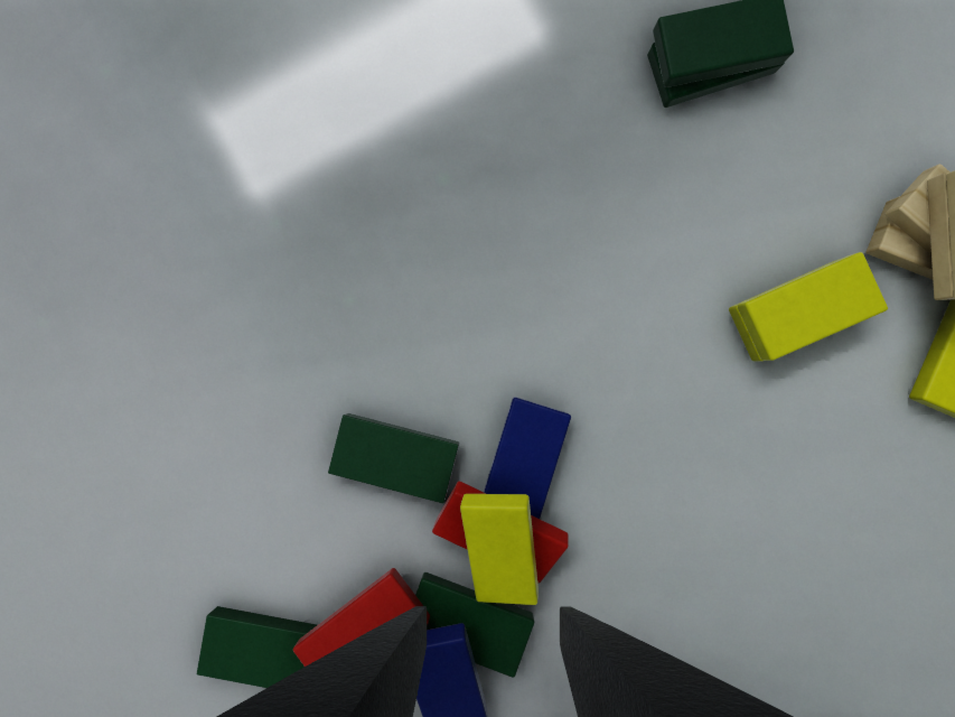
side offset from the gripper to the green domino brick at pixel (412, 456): 1 inch left
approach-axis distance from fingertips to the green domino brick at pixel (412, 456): 2 inches
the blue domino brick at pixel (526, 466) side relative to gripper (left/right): Right
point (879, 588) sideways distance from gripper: 5 inches right
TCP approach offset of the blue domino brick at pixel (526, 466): 2 inches
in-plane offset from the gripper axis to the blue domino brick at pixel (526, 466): 1 inch right and 1 inch up
